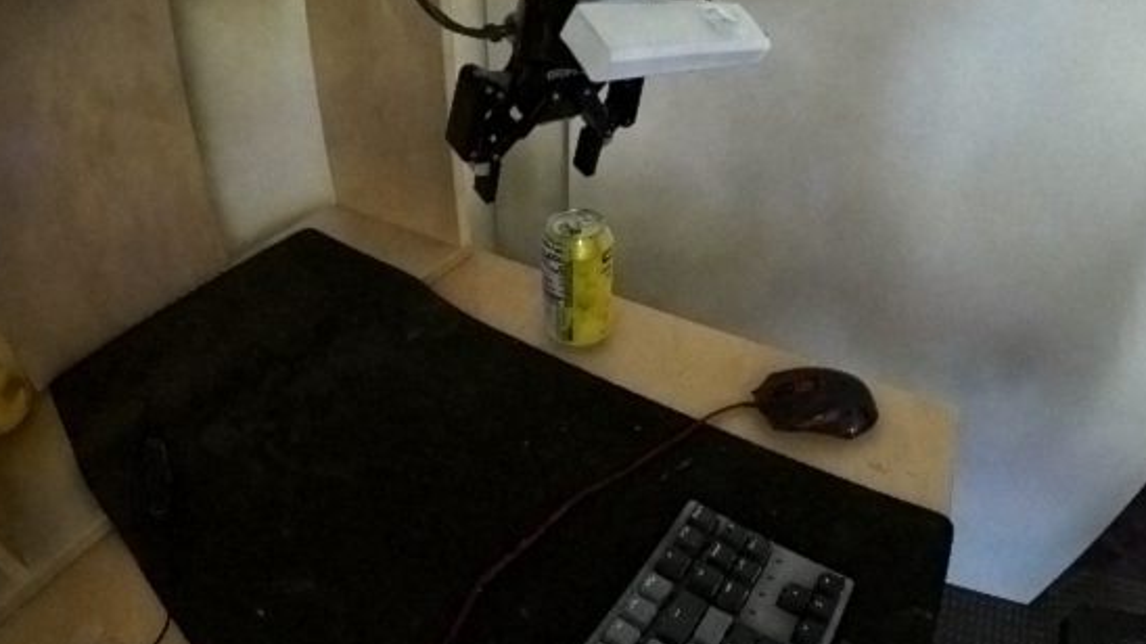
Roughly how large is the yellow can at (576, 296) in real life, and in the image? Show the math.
Actual size ≈ 12.9 cm
Edges: (576, 209), (576, 347)
Apparent size = 347 - 209 = 138 px
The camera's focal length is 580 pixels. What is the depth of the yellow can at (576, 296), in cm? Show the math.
Depth = focal length * actual size / apparent size = 580 * 12.9 / 138 = 54.2 cm
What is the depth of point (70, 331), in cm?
44.2
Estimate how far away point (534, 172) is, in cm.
111.2
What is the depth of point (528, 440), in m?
0.454
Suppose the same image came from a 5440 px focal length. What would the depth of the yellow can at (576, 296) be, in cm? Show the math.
Depth = focal length * actual size / apparent size = 5440 * 12.9 / 138 = 508.5 cm
